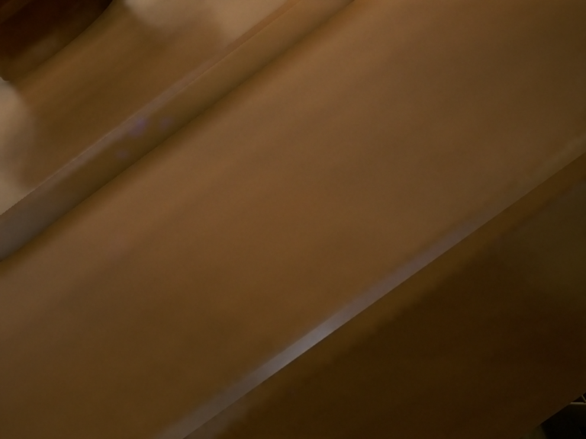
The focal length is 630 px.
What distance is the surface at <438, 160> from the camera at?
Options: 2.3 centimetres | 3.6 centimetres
3.6 centimetres

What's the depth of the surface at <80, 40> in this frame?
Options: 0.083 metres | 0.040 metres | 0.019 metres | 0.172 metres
0.083 metres

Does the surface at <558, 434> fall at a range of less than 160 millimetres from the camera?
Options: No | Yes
Yes

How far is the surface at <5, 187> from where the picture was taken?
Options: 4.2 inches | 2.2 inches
2.2 inches

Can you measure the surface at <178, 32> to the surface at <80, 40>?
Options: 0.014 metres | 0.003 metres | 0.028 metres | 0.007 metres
0.028 metres

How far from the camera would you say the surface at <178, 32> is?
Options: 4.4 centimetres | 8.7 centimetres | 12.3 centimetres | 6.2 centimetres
6.2 centimetres

